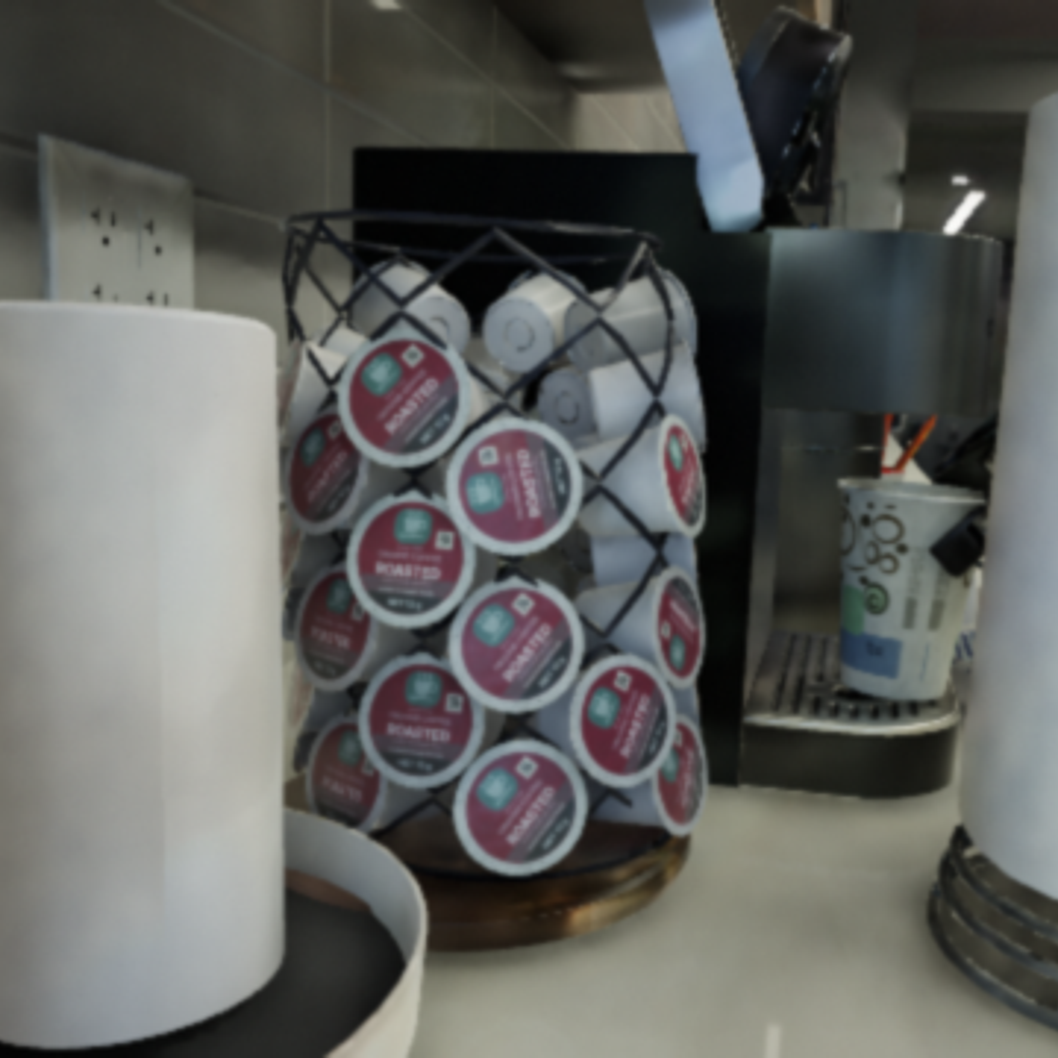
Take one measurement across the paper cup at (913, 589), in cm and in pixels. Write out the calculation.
Physical size ≈ 7.0 cm
Edge pixels: (841, 589), (969, 589)
Size in pixels = 969 − 841 = 128 px
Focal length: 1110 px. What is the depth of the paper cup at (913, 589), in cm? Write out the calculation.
Depth = focal length × physical size / size in pixels = 1110 × 7.0 / 128 = 60.7 cm
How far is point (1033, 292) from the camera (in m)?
0.402
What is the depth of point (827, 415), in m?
0.850
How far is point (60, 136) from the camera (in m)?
0.555
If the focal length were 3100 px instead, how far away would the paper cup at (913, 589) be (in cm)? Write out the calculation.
Depth = focal length × physical size / size in pixels = 3100 × 7.0 / 128 = 169.5 cm
